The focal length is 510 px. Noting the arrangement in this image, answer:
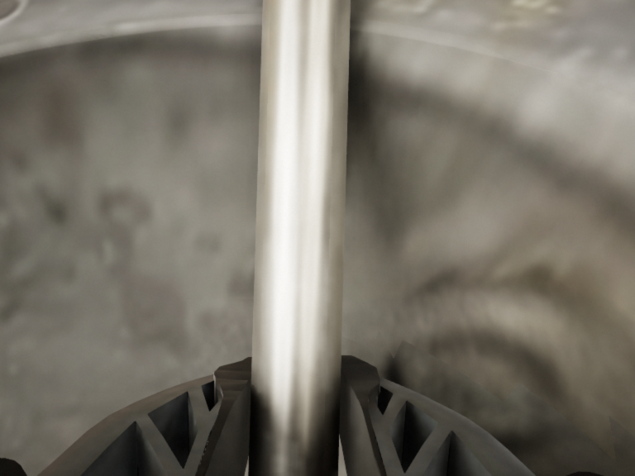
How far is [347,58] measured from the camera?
0.097 metres

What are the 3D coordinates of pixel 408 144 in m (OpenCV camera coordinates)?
(0.020, -0.021, 0.114)

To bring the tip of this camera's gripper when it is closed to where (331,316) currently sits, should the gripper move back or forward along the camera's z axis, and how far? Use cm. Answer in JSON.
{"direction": "back", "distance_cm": 2.5}

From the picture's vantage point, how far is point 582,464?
0.105m

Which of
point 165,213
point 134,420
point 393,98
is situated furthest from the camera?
point 165,213

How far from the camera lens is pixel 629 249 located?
91 mm

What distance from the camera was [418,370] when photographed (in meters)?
0.133

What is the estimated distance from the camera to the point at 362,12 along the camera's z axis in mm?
106

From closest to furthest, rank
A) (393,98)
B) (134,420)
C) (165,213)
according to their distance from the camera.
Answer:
(134,420) → (393,98) → (165,213)

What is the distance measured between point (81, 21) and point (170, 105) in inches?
1.07

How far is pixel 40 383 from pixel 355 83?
130mm

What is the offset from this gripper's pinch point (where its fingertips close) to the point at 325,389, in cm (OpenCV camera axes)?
(0.6, -0.8, -2.7)

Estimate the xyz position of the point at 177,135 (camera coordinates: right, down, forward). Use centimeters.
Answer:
(-3.7, -2.7, 13.4)

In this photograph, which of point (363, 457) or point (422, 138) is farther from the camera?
point (422, 138)

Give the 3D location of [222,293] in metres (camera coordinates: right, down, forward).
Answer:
(-0.029, 0.017, 0.157)

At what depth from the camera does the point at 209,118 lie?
13.0 centimetres

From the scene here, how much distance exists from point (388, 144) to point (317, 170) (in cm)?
3.1

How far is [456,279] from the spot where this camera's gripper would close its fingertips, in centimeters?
4.5

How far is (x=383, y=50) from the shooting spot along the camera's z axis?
0.105 m

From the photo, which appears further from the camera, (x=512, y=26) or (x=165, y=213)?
(x=165, y=213)

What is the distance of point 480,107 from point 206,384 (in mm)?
76

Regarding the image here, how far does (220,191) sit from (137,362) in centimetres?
6.3

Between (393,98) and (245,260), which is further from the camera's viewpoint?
(245,260)

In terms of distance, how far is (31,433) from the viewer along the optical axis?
0.157 meters

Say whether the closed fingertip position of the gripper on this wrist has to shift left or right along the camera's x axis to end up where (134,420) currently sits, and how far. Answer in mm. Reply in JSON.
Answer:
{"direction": "left", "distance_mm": 23}

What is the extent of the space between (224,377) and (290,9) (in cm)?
6.9

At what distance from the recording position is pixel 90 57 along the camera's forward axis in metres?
0.122
